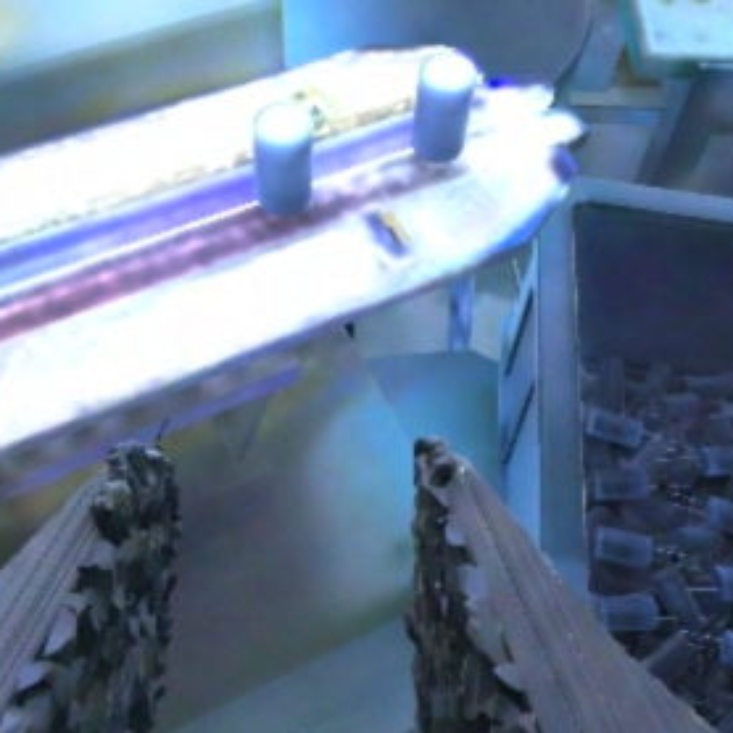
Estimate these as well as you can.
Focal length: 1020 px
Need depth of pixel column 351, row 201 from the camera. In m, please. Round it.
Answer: approximately 0.24 metres
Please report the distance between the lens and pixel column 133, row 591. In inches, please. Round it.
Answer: approximately 3 inches
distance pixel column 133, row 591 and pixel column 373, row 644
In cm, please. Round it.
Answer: approximately 25 centimetres
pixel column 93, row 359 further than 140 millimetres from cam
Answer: yep
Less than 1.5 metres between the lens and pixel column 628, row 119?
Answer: yep
